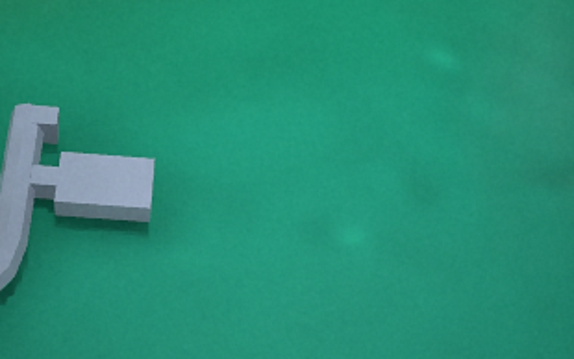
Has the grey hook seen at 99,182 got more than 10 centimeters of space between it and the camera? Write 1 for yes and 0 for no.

1

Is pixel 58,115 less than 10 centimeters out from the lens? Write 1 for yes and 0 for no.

0

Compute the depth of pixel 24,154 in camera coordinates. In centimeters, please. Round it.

16

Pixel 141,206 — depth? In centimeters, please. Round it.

16

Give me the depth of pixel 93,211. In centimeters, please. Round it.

16

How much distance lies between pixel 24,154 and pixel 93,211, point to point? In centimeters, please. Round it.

1

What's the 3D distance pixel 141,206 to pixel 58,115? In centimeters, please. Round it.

2

